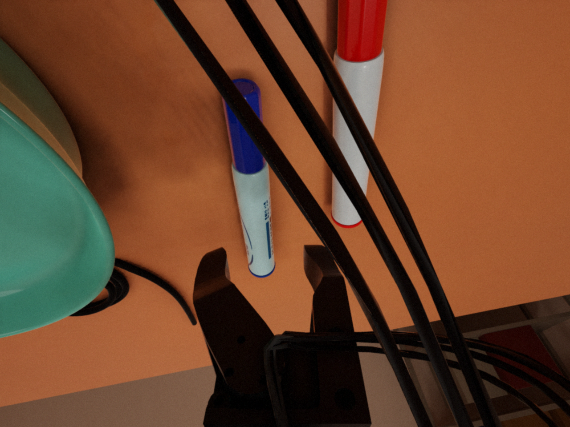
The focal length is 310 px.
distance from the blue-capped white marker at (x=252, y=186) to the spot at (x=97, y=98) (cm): 7
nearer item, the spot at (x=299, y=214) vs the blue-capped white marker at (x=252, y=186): blue-capped white marker at (x=252, y=186)
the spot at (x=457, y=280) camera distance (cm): 34
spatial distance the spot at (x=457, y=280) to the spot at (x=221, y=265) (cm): 32
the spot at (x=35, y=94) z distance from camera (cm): 10
